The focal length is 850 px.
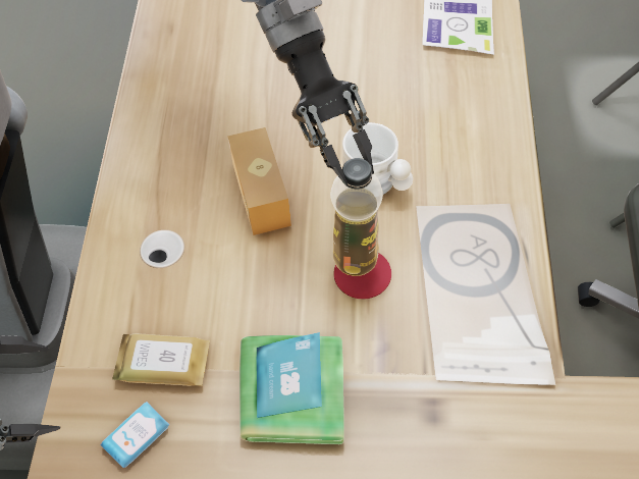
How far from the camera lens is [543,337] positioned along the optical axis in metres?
1.282

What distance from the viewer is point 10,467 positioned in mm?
1936

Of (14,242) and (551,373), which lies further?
(14,242)

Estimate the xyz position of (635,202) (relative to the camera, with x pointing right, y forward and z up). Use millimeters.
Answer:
(684, 1825, 80)

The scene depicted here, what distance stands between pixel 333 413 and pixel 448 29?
0.819 metres

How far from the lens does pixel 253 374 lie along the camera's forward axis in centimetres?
124.3

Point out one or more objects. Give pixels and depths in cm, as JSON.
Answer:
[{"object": "plastic bottle", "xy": [358, 234], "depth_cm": 122.3}, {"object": "flat blue rectangle", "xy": [291, 382], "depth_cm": 123.0}, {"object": "white printed leaflet", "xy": [450, 10], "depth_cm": 167.4}, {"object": "green folded cloth", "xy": [325, 429], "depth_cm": 119.4}, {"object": "flat rectangular sheet", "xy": [479, 282], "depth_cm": 134.2}]

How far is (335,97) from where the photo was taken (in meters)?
1.129

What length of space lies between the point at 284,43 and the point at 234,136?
34.5 centimetres

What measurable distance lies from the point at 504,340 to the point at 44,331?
1021mm

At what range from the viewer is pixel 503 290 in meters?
1.333

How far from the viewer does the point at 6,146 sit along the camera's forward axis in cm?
144.8

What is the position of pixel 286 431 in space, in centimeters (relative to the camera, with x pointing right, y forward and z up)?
(-4.5, 119.6, -26.7)

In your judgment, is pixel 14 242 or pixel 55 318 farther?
pixel 55 318

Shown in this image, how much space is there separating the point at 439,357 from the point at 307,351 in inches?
7.84

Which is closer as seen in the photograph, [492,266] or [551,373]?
[551,373]

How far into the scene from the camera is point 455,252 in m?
1.374

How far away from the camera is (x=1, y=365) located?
1853 mm
